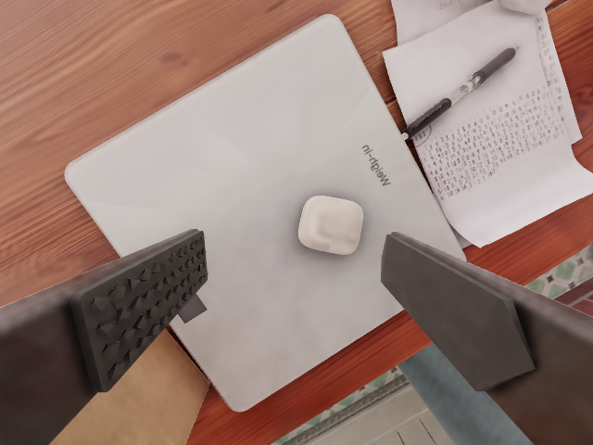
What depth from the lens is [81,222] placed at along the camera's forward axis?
6.83 inches

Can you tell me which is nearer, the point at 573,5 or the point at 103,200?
the point at 103,200

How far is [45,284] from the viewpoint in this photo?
0.176 meters

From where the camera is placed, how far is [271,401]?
19.2cm

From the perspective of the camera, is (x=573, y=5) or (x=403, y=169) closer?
(x=403, y=169)

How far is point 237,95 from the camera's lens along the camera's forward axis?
15.2 cm

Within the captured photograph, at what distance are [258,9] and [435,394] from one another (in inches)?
24.35

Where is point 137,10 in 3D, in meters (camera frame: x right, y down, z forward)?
(-0.141, -0.188, 0.162)

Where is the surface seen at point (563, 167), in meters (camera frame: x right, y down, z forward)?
(0.280, -0.058, 0.192)

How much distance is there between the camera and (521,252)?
0.201 metres

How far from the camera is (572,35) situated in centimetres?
18.8

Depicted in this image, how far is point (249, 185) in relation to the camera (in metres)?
0.156

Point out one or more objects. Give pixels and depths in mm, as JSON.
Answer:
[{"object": "pen", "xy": [489, 70], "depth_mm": 168}, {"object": "small white rounded case", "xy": [321, 233], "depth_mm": 137}]

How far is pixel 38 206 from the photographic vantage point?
17.0 centimetres

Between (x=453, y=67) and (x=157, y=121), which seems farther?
(x=453, y=67)

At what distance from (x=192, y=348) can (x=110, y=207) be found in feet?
0.453

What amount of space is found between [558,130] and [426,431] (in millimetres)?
891

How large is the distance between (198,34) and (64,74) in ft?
0.407
